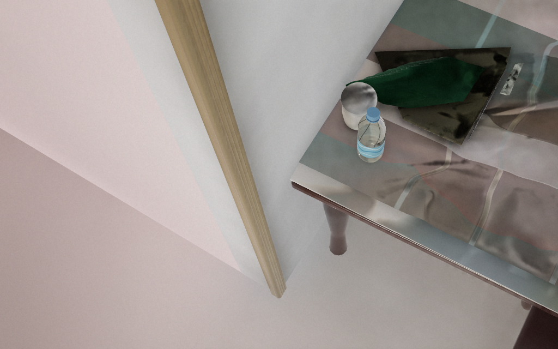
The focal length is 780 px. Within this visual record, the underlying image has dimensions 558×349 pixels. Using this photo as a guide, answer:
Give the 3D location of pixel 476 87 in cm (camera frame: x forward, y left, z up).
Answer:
(204.6, -52.1, 22.9)

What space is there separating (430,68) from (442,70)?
0.031 m

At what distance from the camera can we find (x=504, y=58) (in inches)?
81.59

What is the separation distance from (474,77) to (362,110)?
32.9cm

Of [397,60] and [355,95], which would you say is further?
[397,60]

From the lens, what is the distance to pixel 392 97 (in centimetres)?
201.6

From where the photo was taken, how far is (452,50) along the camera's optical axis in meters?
2.095

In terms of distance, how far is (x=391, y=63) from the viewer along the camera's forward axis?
2096 millimetres

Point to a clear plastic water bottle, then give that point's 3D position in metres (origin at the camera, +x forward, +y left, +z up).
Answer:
(373, 136), at (1.862, -0.227, 0.092)

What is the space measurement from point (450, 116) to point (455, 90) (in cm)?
6.9

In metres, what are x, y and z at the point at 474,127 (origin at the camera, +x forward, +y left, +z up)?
(2.006, -0.506, 0.122)

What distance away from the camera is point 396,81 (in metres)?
2.018

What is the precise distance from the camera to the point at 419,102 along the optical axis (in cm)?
201.5

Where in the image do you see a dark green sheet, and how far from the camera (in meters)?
[450,75], 2.032 meters

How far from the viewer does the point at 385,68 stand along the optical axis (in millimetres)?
2091

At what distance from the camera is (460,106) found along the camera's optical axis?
202.9 cm

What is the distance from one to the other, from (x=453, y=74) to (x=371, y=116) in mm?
357
